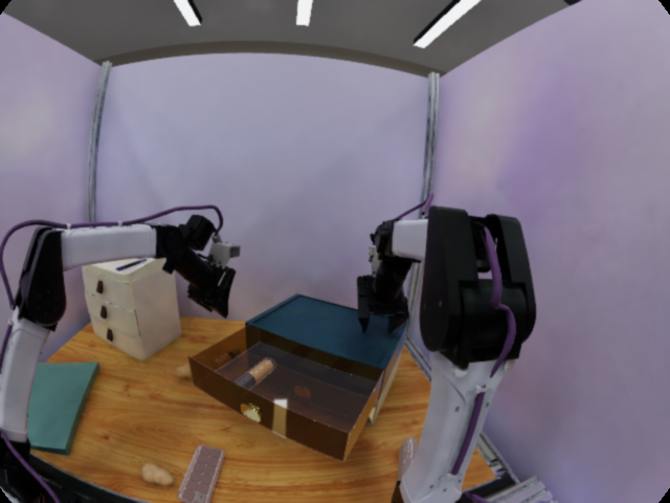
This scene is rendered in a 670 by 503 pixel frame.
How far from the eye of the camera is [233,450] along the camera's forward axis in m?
0.417

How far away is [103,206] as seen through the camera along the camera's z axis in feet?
2.529

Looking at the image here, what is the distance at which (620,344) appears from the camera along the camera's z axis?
0.827 feet

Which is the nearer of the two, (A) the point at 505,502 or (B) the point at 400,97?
(A) the point at 505,502

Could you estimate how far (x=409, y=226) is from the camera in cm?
37.2

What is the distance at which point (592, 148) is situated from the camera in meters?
0.314

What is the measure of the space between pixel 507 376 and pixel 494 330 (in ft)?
1.481

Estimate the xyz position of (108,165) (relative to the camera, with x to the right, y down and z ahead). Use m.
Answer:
(-0.803, -0.306, 0.742)

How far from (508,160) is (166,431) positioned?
36.96 inches

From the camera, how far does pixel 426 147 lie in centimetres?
89.2

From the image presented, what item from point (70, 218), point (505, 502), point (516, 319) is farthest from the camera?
point (70, 218)

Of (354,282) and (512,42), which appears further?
(354,282)

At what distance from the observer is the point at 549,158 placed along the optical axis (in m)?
0.419

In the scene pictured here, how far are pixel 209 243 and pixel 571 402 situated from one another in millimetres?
1033

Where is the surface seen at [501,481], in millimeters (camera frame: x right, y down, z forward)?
(325, 447, 350)

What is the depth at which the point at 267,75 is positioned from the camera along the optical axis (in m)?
0.772

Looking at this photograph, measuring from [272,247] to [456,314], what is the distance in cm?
77.4
